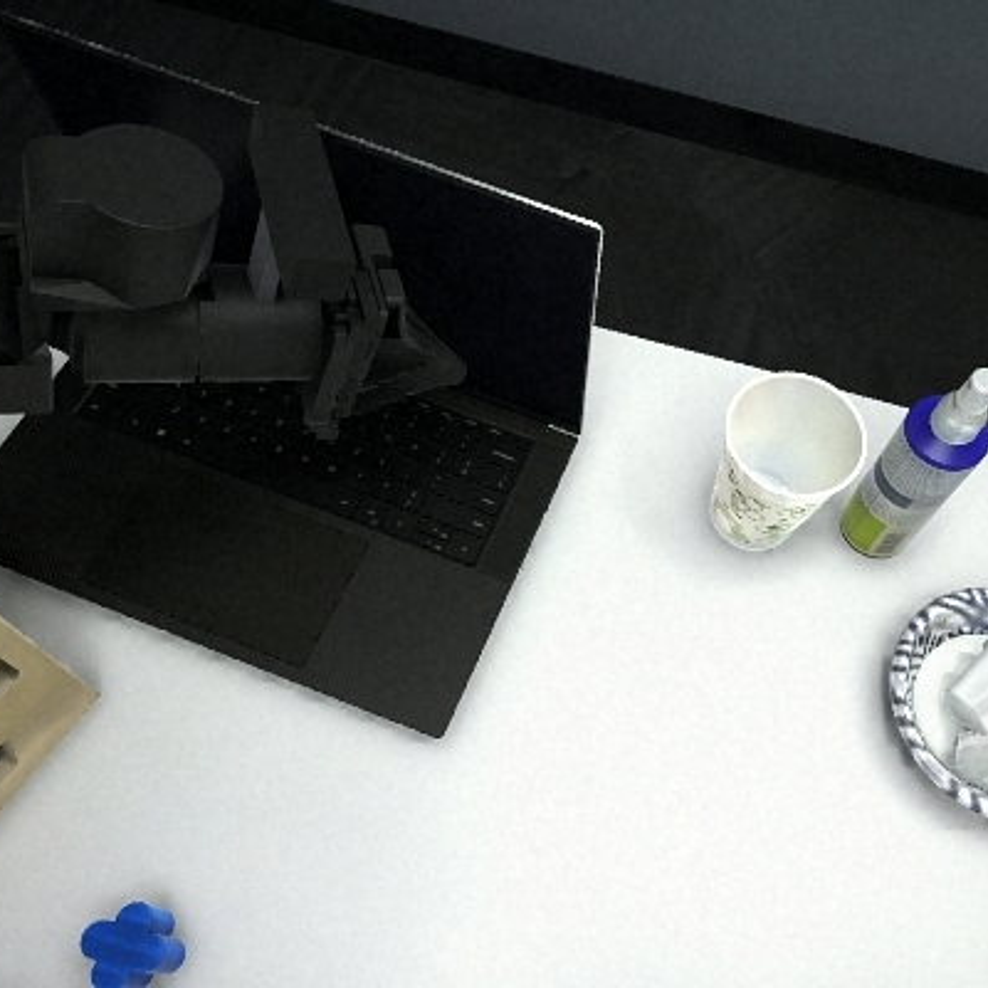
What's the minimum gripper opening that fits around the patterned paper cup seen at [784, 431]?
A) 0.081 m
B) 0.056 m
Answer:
A) 0.081 m
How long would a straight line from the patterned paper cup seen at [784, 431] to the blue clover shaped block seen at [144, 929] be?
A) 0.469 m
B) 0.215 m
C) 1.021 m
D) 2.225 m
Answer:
A) 0.469 m
